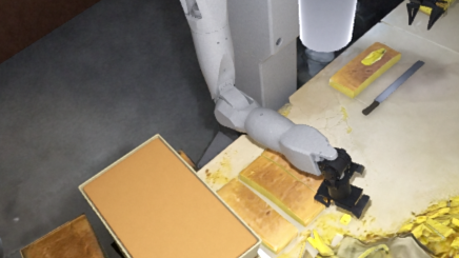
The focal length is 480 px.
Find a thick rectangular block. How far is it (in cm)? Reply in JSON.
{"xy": [358, 74], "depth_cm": 172.4}
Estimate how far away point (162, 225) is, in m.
1.214
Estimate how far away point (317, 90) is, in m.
1.771
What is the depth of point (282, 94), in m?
1.818
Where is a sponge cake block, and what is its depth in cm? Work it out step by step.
Location: (278, 182)
Endpoints: (249, 165), (317, 215)
Span in pixels = √((317 − 249)² + (215 − 165)²) = 84 px
True span ≈ 26.7 cm
Distance from the camera = focal length × true span / span in pixels = 480 × 26.7 / 84 = 152.6 cm
